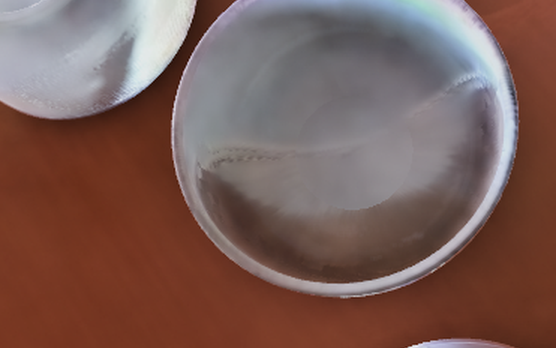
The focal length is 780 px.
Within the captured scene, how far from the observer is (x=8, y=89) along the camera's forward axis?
30.7 cm

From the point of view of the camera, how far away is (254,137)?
30.3 cm

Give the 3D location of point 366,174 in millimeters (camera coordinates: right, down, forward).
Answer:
(33, 0, 294)

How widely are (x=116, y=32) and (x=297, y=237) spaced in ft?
0.342

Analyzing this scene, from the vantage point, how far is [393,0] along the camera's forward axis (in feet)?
0.915

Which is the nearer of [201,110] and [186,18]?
[201,110]

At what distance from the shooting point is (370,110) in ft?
0.981

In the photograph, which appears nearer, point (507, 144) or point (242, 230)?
point (507, 144)

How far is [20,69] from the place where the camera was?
0.297m

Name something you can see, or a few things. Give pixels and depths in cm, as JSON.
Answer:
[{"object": "bowl", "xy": [358, 191], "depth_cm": 29.4}]

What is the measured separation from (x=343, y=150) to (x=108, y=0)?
0.346 ft

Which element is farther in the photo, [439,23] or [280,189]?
[280,189]

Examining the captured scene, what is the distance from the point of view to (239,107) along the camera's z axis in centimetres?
30.1

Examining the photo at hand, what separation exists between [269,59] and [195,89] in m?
0.041

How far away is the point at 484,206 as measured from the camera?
23.8 centimetres

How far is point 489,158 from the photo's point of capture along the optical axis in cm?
27.2

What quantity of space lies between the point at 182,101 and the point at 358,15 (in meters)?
0.078

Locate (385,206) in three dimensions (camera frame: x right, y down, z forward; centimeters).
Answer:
(4.0, 1.2, 29.0)
